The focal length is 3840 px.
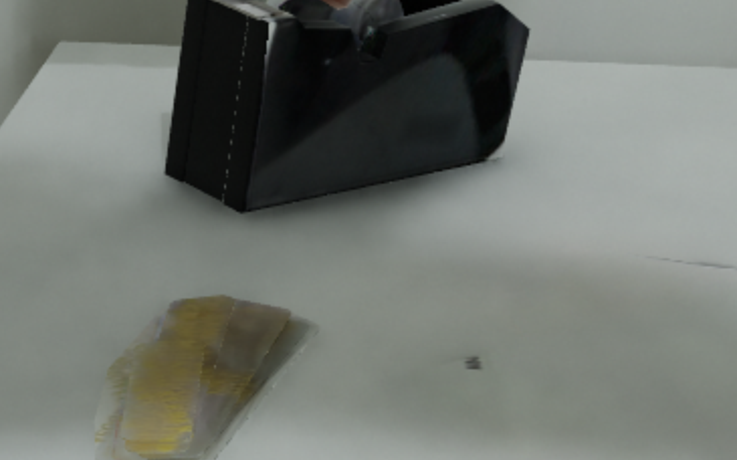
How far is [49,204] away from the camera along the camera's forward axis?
4.535ft

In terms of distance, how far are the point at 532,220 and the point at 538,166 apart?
0.062 meters

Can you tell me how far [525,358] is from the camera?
124.0cm

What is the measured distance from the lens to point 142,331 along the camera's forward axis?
125.8 cm

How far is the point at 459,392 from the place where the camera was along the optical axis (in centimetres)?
121.1

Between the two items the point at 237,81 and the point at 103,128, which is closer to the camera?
the point at 237,81

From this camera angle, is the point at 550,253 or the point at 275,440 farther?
the point at 550,253

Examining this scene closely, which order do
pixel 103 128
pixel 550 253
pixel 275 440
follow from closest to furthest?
pixel 275 440 < pixel 550 253 < pixel 103 128

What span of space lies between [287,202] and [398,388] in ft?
0.592

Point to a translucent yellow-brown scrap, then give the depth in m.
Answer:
(172, 368), 1.208 m

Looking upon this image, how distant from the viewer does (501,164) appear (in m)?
1.427

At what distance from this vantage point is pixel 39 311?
1279 millimetres

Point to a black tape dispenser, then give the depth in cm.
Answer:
(269, 81), 136.1 cm

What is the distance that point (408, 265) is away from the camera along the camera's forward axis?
4.339 feet

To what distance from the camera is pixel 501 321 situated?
1271 mm

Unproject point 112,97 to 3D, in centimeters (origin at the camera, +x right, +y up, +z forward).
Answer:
(-10.0, 5.2, 150.3)

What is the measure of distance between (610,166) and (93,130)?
0.653ft

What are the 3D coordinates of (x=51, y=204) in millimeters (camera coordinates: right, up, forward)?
(-114, 9, 1382)

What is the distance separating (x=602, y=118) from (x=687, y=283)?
0.186 m
